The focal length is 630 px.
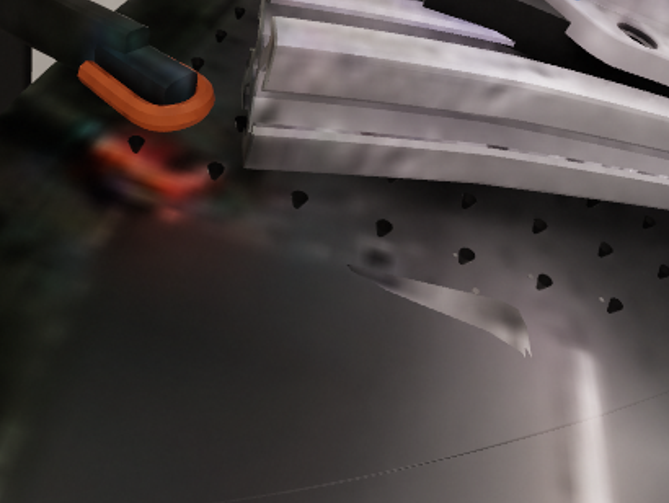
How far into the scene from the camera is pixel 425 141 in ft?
0.607

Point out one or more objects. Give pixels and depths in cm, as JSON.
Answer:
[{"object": "pale grey strip", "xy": [506, 327], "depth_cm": 18.2}]

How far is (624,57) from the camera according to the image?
0.177 metres

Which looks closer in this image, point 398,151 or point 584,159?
point 398,151

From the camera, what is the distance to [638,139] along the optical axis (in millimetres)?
188

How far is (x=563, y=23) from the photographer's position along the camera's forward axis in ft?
0.598

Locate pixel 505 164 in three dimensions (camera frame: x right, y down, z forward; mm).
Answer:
(54, -28, 194)

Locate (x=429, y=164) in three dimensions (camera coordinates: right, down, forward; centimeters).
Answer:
(2.9, -2.7, 19.0)

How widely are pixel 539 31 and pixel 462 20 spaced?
2.5 centimetres

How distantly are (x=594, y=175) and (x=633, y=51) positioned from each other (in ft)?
0.149

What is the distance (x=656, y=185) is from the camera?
0.205 m

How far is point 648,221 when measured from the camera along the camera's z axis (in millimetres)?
220

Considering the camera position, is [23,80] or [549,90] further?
[23,80]

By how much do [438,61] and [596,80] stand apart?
59 mm

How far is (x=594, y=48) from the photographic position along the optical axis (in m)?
0.178

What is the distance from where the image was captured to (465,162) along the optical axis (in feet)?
0.629

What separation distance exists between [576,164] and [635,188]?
0.030 meters
